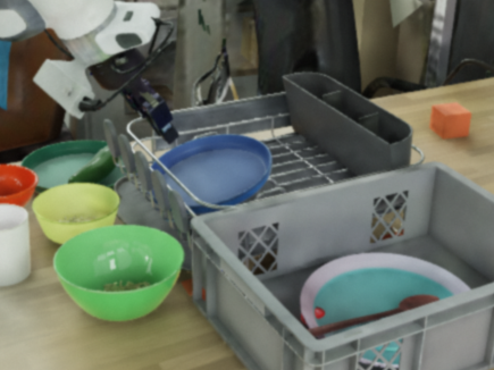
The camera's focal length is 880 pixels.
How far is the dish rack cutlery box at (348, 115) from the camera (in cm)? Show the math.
True size ~ 11.0 cm
Opposite edges: (326, 153), (361, 95)
Apparent size = sqrt((361 - 326)**2 + (153 - 95)**2) = 68 px
Depth = focal length * true size / apparent size = 880 * 11.0 / 68 = 142.4 cm
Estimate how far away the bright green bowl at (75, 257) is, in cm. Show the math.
True size ~ 15.4 cm
Opposite edges: (57, 272), (179, 272)
Apparent size = 179 - 57 = 122 px
Depth = focal length * true size / apparent size = 880 * 15.4 / 122 = 111.1 cm
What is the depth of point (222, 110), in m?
1.421
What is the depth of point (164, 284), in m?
1.050
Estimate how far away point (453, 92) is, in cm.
186.0
